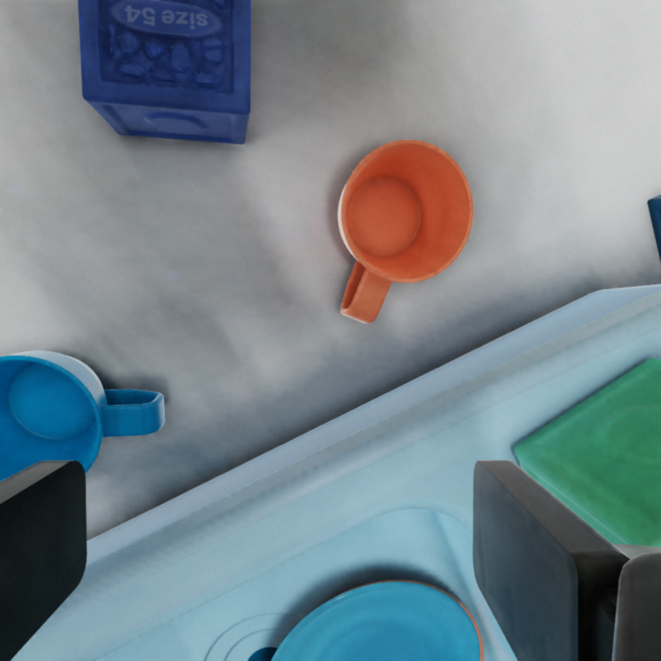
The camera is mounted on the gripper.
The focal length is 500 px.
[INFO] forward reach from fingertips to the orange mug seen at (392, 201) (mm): 142
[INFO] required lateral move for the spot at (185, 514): left
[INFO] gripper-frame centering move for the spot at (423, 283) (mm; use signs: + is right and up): 55, 47
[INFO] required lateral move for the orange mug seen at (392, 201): right
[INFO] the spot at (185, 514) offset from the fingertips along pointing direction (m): 0.102
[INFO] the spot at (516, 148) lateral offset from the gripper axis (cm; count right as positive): 10.0
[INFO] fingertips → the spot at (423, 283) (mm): 169
